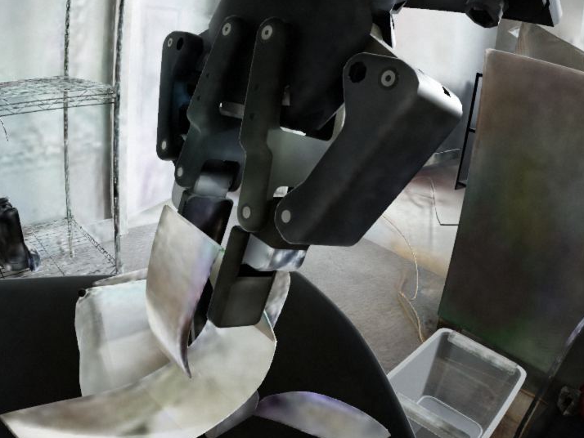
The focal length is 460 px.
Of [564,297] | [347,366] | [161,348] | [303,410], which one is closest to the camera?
[161,348]

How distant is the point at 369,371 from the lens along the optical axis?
0.411 metres

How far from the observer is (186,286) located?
0.170 m

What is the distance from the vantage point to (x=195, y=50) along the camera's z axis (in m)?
0.183

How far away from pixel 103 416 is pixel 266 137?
134mm

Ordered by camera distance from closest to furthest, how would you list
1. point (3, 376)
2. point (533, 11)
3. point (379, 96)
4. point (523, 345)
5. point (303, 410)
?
point (379, 96) → point (533, 11) → point (303, 410) → point (3, 376) → point (523, 345)

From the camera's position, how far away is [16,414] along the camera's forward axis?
0.472ft

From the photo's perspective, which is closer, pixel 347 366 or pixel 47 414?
pixel 47 414

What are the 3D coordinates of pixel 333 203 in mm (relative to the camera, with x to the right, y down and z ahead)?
(11, -4, 122)

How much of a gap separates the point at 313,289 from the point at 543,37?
2.476ft

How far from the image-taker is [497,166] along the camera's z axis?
0.912 meters

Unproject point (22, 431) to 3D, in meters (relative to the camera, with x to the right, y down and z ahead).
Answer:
(-0.099, 0.078, 0.138)

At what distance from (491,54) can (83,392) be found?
2.949 ft

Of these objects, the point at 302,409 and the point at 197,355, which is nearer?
the point at 197,355

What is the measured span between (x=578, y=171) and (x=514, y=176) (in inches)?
5.57

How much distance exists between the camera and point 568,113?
76.2 cm

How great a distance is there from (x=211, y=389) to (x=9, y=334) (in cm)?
28.8

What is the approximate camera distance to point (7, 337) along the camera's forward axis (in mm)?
364

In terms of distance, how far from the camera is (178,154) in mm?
188

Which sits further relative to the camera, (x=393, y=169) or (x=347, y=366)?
(x=347, y=366)

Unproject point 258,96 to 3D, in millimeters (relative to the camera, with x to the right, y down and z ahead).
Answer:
(-10, -37, 139)

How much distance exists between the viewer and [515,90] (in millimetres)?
824

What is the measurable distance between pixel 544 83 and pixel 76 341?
0.870 m
